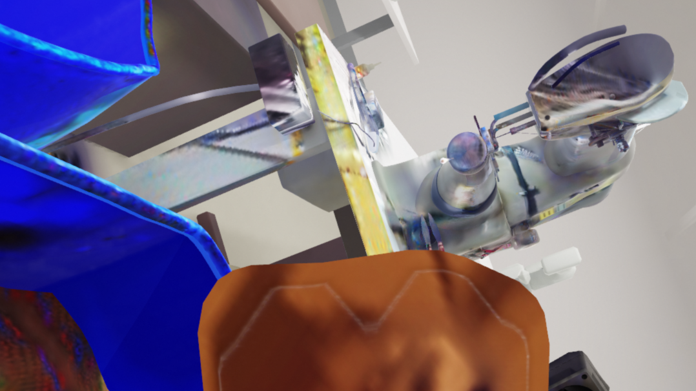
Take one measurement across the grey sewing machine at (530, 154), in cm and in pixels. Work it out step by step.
Actual size: about 52.1 cm
Edge pixels: (394, 235), (674, 69)
Size in the image = sqrt((674 - 394)^2 + (235 - 69)^2) = 326 px
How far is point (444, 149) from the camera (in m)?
1.18
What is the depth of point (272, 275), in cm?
8.4
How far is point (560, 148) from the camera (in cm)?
112.0
